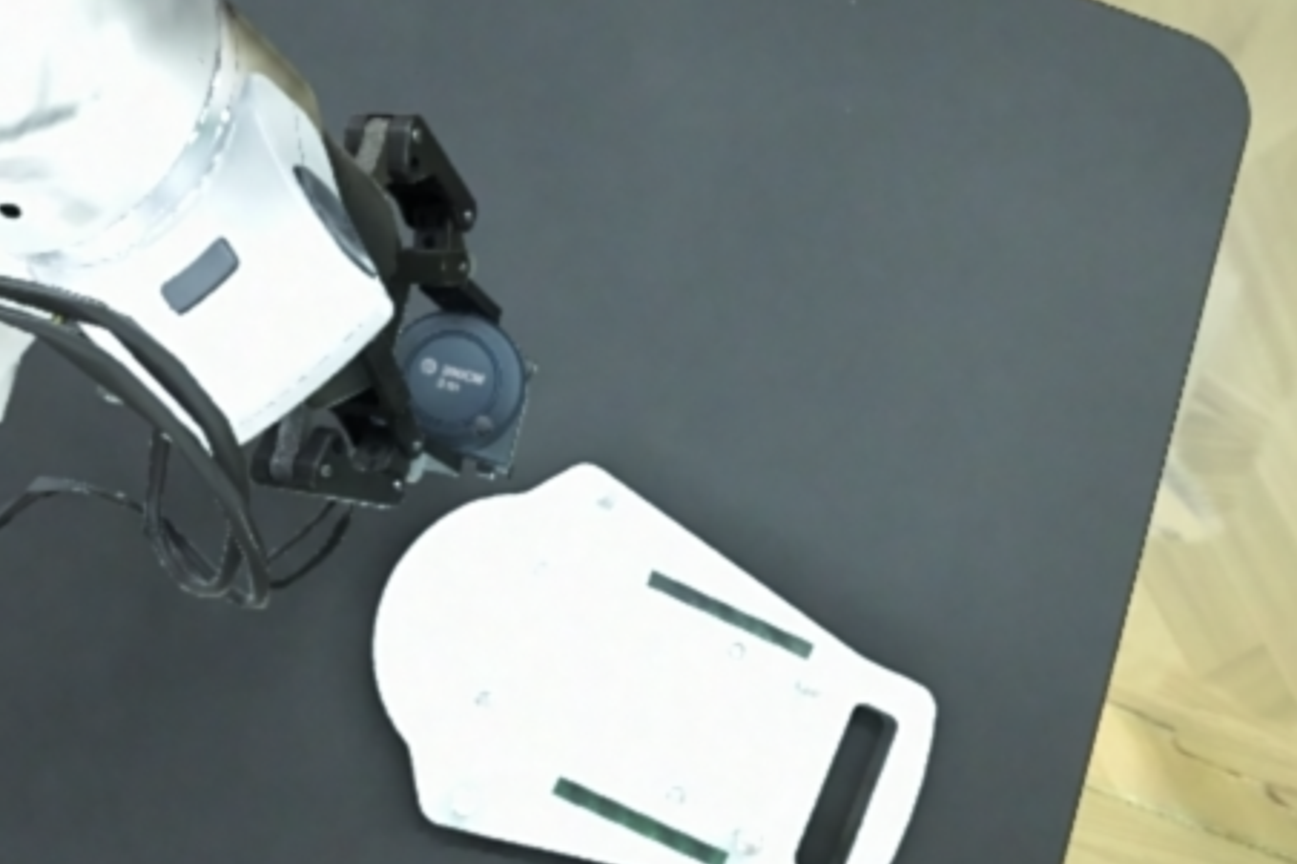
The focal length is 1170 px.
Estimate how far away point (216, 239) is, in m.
0.28
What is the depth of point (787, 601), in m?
0.61
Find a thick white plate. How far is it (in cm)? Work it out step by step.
Position in the image: (606, 724)
Edges: (378, 608), (926, 754)
Span in the image = √((926 − 378)² + (754 − 608)²) = 567 px
Actual span ≈ 28.1 cm
Distance from the camera = focal length × actual span ÷ span in the image = 1170 × 28.1 ÷ 567 = 58.0 cm
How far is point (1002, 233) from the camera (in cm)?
65.2
